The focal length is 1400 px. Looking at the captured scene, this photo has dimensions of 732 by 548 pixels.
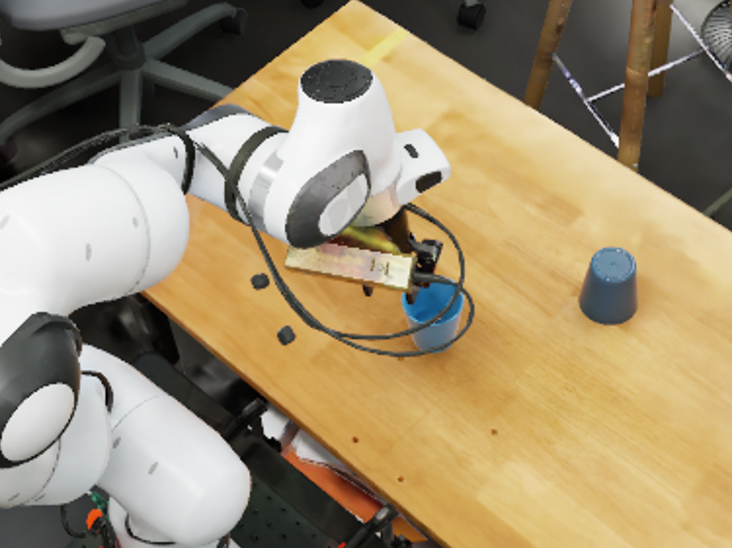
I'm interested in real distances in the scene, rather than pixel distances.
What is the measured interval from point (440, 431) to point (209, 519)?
52.2cm

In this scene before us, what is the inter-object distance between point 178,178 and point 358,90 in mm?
186

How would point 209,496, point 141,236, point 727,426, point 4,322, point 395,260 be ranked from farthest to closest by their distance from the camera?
point 727,426 → point 395,260 → point 209,496 → point 141,236 → point 4,322

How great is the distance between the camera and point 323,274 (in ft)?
4.629

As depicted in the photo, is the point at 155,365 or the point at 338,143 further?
the point at 155,365

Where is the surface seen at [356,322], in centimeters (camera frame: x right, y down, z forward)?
(-1.3, 6.4, 185.3)

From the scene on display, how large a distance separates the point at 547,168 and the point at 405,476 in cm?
52.4

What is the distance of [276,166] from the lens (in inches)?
51.18

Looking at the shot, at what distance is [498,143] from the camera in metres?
2.021

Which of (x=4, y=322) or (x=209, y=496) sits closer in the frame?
(x=4, y=322)

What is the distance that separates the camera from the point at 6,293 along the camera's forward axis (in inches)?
40.89

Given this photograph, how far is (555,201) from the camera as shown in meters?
1.953

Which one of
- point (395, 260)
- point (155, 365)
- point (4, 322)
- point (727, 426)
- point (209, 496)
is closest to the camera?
point (4, 322)

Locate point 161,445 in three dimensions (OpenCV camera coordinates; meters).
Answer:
(-0.190, 0.159, 1.295)

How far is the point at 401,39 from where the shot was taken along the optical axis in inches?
84.87

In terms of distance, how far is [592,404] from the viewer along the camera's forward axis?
5.776ft

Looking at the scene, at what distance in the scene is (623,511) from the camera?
5.489 feet

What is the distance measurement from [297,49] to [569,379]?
0.707 m

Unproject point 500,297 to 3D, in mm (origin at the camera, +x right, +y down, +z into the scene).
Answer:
(178, 31, 1863)

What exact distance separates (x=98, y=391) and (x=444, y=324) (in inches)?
23.23

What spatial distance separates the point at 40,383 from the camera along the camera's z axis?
1.002 m

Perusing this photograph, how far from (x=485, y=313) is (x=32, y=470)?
837 mm

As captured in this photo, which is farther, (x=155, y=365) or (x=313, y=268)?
(x=155, y=365)
